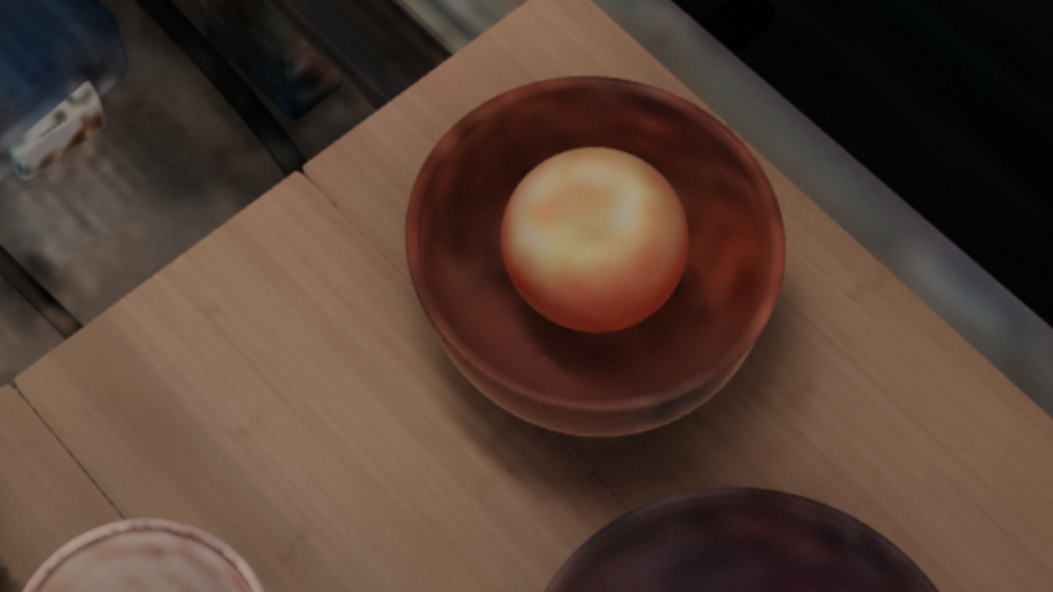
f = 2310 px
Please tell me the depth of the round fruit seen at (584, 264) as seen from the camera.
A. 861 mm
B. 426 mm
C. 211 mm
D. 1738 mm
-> A
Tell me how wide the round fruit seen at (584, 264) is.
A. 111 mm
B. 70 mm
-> B
